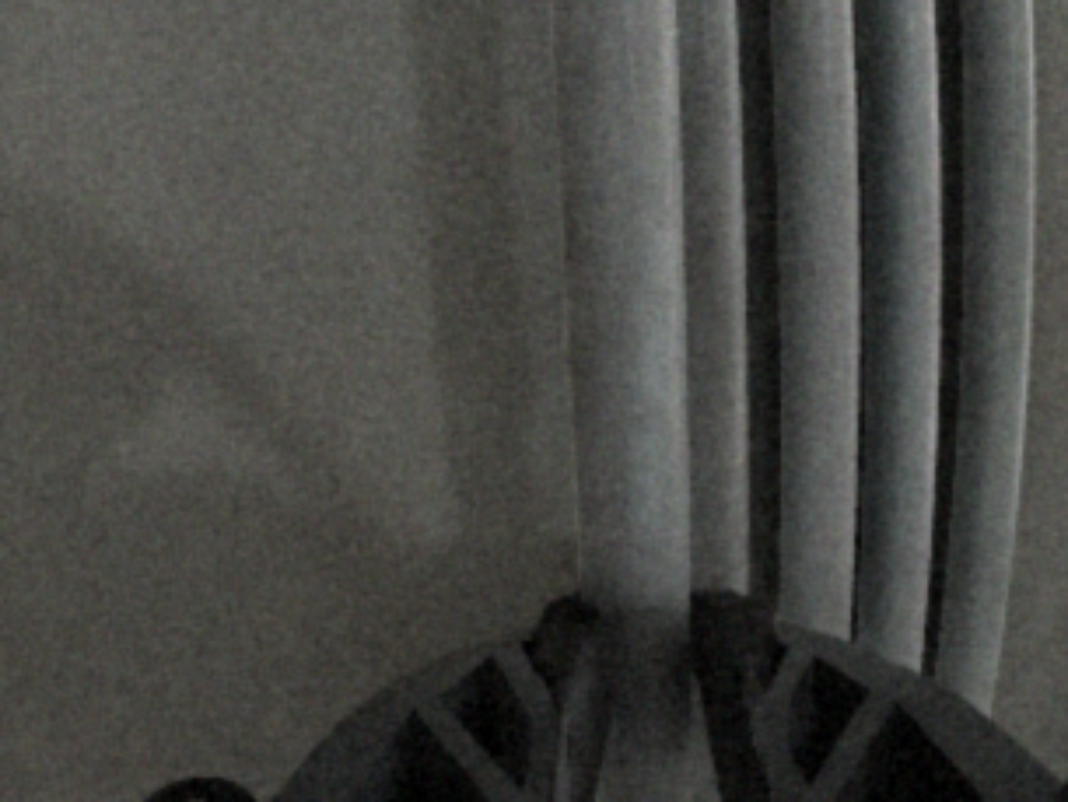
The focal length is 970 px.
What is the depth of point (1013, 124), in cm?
14.3
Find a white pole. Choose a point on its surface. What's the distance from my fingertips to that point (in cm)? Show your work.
Where the fingertips would meet: at (636, 652), depth ≈ 11.6 cm
White pole: at (621, 337), depth ≈ 9.1 cm
Forward = object depth - fingertip depth = 9.1 - 11.6 = -2.5 cm
Right of the fingertips ≈ -0.2 cm
Down from the fingertips ≈ -3.9 cm
Straight-line distance = sqrt(forward^2 + right^2 + down^2) = sqrt((-2.5)^2 + (-0.2)^2 + (-3.9)^2) = 4.6 cm
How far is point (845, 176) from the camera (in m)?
0.13
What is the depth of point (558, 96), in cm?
8.9
